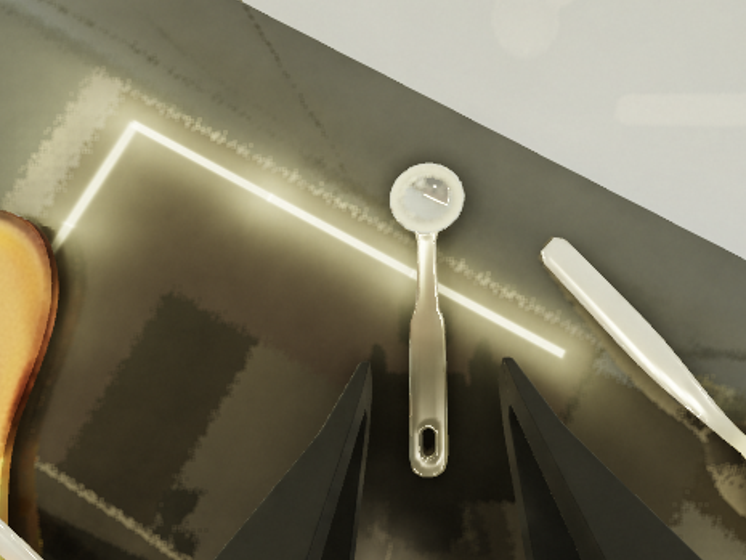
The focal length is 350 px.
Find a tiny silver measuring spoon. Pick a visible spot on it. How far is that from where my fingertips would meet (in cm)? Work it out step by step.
Where the fingertips would meet: at (435, 371), depth ≈ 12.5 cm
Tiny silver measuring spoon: at (427, 214), depth ≈ 14.4 cm
Ahead = object depth - fingertip depth = 14.4 - 12.5 = 1.9 cm
Right of the fingertips ≈ -0.2 cm
Down from the fingertips ≈ -5.8 cm
Distance = sqrt(ahead^2 + right^2 + down^2) = sqrt(1.9^2 + (-0.2)^2 + (-5.8)^2) = 6.1 cm
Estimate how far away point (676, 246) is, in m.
0.14
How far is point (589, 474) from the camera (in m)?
0.07
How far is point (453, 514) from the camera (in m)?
0.13
